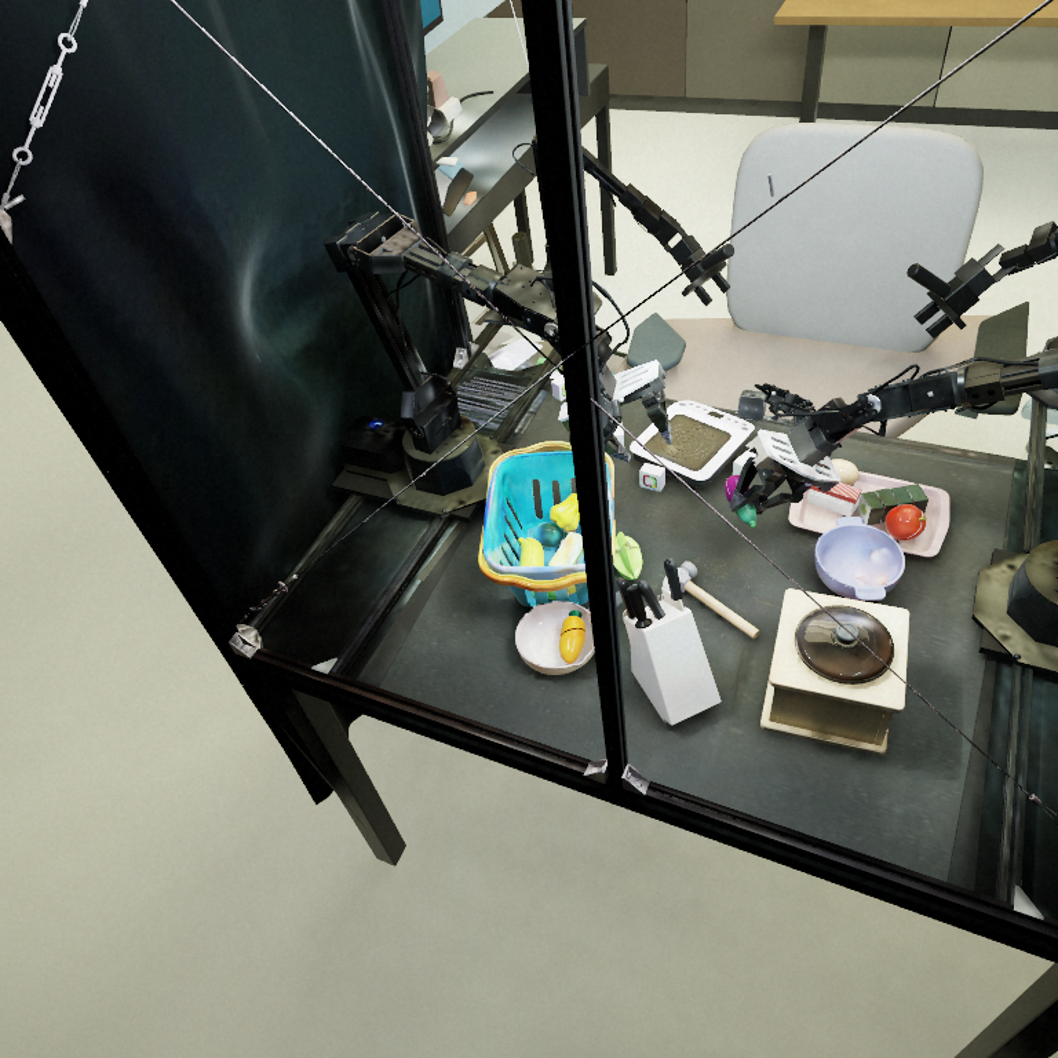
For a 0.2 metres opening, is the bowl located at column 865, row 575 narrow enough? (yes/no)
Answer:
Yes
